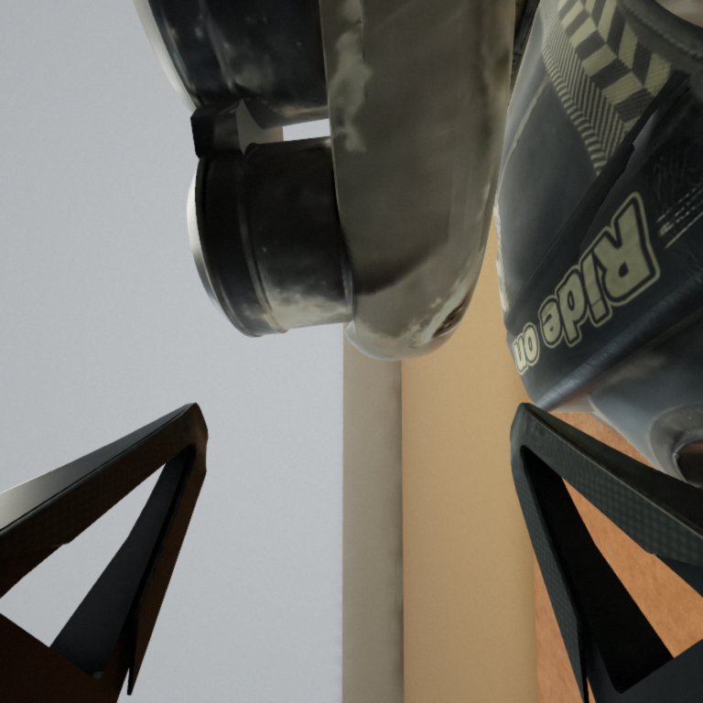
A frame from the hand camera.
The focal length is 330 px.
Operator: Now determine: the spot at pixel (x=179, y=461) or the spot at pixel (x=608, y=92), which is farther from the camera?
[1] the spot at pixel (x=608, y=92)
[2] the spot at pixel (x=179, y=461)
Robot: [1] the spot at pixel (x=608, y=92)
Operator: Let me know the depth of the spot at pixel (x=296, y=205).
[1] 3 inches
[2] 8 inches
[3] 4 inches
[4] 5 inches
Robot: [4] 5 inches
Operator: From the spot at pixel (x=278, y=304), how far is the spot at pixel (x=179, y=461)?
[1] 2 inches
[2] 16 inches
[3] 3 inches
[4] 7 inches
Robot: [3] 3 inches
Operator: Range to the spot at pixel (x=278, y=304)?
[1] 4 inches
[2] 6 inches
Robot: [2] 6 inches
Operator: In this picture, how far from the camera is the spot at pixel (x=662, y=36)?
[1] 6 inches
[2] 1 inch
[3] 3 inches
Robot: [1] 6 inches
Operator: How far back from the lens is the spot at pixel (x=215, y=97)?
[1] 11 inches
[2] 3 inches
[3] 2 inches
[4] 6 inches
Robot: [4] 6 inches
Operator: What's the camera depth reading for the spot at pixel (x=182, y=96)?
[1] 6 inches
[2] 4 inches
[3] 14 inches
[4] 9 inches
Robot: [1] 6 inches
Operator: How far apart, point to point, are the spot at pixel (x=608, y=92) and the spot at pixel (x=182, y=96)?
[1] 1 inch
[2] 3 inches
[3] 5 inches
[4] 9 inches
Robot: [4] 9 inches
